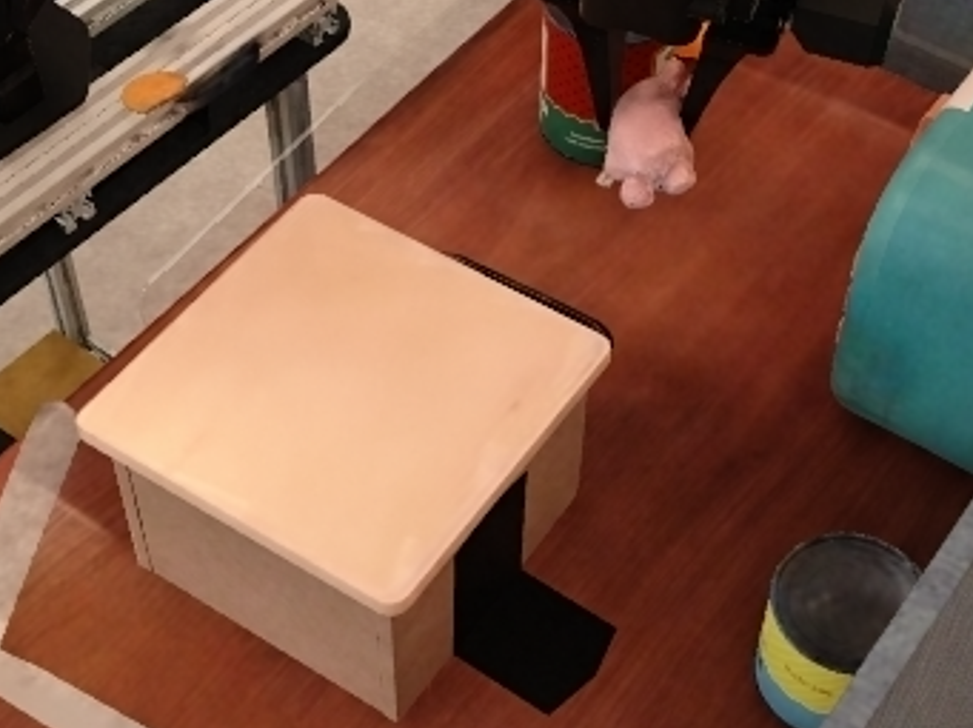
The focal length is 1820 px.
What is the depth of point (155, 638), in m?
0.754
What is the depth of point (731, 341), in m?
0.869
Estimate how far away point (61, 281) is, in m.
1.464
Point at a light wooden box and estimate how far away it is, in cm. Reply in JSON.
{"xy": [258, 463], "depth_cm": 68.4}
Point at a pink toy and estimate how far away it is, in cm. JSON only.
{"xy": [651, 132], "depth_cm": 77.1}
